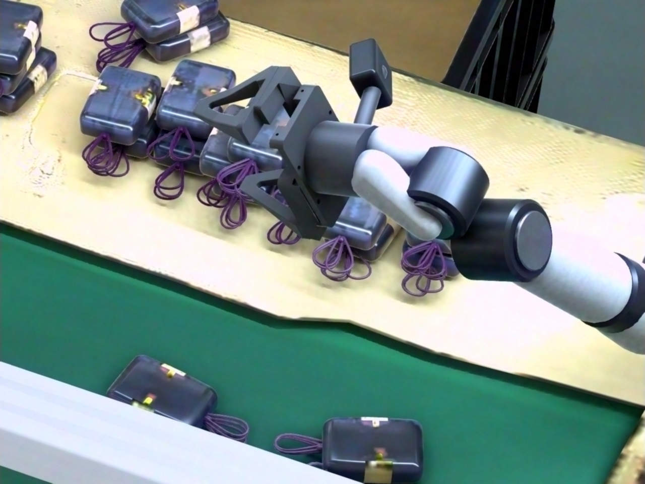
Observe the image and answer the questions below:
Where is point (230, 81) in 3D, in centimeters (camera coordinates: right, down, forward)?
(-8.8, -15.4, 240.5)

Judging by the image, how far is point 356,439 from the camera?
2.159m

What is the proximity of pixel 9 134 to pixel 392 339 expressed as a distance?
0.431 m

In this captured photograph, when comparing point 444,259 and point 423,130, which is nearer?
point 444,259

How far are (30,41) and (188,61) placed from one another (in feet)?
0.498

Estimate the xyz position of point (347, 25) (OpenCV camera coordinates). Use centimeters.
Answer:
(2.9, -24.4, 283.7)

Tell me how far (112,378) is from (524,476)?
0.373 metres

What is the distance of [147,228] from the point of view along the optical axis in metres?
2.332

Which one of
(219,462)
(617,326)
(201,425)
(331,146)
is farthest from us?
(201,425)

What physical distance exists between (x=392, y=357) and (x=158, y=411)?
0.750ft

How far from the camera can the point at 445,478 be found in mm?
2169

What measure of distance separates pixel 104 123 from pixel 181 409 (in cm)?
32.6

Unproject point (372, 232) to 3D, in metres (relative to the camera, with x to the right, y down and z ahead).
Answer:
(0.045, -0.008, 2.278)

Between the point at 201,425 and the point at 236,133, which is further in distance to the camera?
the point at 201,425

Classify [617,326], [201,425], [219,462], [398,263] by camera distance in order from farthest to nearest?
[398,263] > [201,425] > [617,326] > [219,462]

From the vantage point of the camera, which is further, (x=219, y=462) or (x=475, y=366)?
(x=475, y=366)

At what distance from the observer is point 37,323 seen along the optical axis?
2265 mm

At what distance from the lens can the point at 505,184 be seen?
2400mm

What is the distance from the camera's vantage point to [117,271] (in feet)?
7.593

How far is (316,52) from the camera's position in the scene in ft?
8.250

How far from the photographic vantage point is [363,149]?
192.0 cm

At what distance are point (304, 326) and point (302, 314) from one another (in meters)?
0.016

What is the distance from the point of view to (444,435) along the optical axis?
220.2cm
